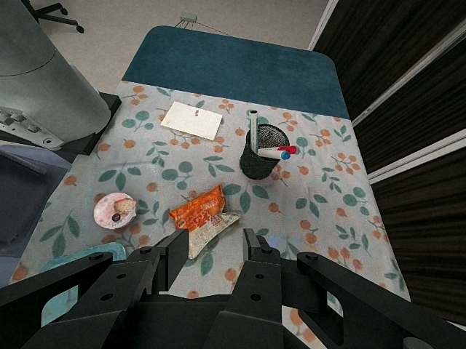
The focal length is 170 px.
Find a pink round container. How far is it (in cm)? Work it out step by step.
Pixel: (123, 204)
Endpoints: (115, 192), (115, 228)
Size in pixels = 228 - 192 = 36 px
Real size: about 6.5 cm
Depth = focal length * real size / size in pixels = 170 * 6.5 / 36 = 30.7 cm
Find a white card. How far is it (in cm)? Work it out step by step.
Pixel: (208, 129)
Endpoints: (167, 113), (218, 127)
Size in pixels = sqrt((218 - 167)^2 + (127 - 113)^2) = 53 px
Real size: about 14.1 cm
Depth = focal length * real size / size in pixels = 170 * 14.1 / 53 = 45.2 cm
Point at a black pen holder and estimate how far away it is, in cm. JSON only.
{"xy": [263, 168], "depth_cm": 34.5}
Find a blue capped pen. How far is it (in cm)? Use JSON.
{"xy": [278, 155], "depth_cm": 29.6}
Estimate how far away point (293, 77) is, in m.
0.586
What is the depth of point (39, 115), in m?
0.298
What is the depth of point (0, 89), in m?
0.264
